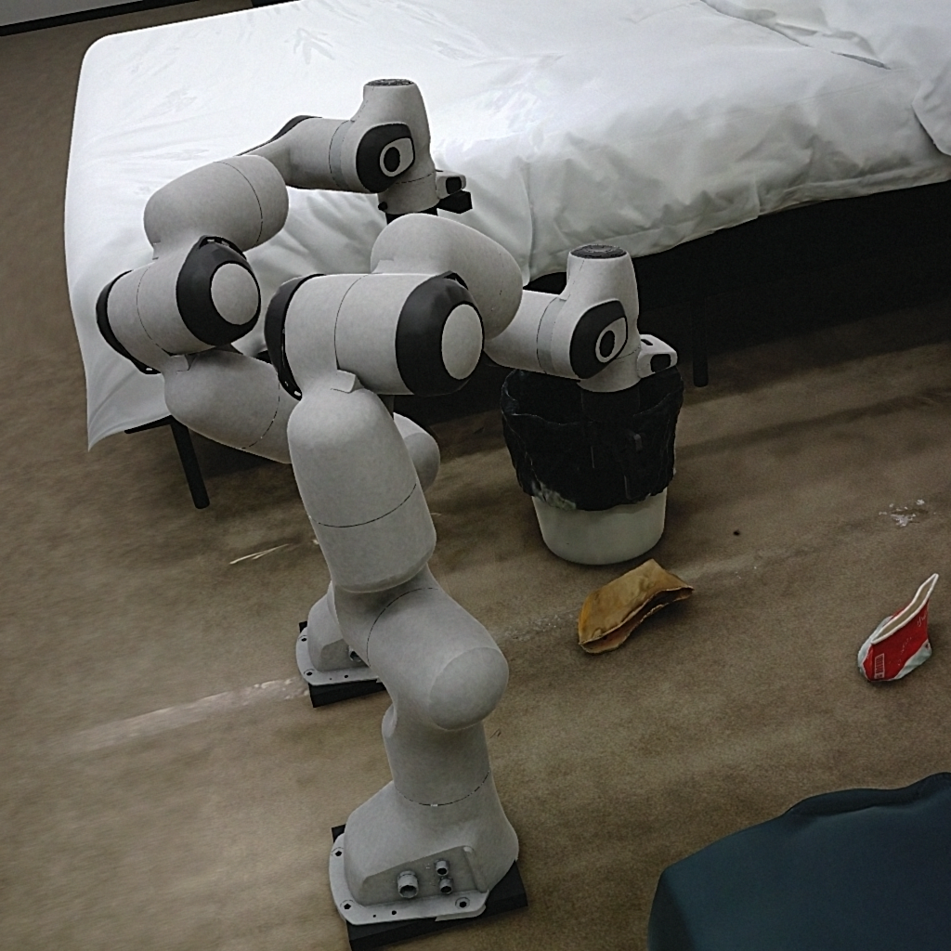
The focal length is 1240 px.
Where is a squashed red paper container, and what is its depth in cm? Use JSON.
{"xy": [891, 644], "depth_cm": 160.6}
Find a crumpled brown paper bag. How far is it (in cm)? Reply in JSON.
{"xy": [640, 588], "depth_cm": 178.6}
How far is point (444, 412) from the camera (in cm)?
241.1
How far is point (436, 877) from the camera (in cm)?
138.8
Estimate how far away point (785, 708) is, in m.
1.62
